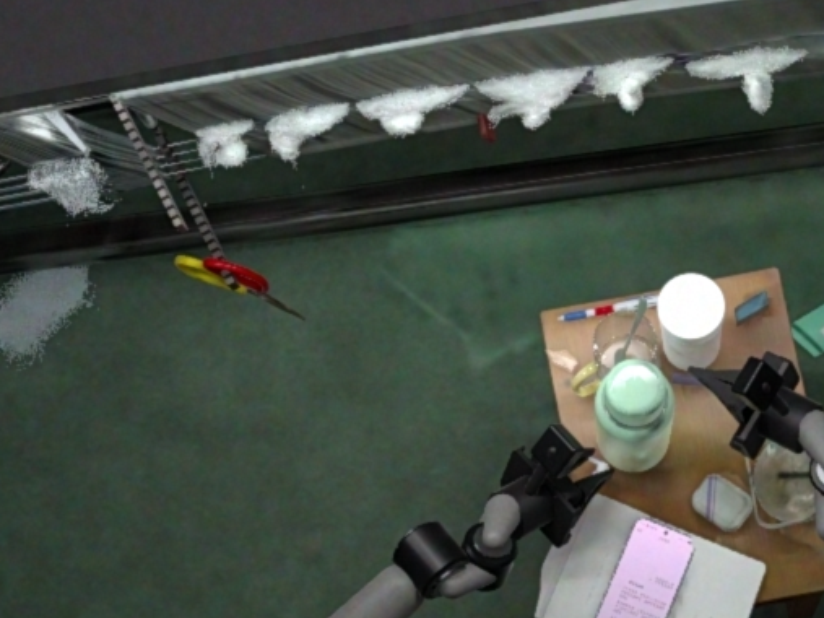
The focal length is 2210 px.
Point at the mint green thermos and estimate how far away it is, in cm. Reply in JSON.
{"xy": [649, 439], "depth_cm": 228.5}
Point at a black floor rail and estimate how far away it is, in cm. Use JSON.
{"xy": [483, 199], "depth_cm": 297.5}
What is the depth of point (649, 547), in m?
2.419
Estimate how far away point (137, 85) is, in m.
1.690
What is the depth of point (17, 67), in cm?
167.8
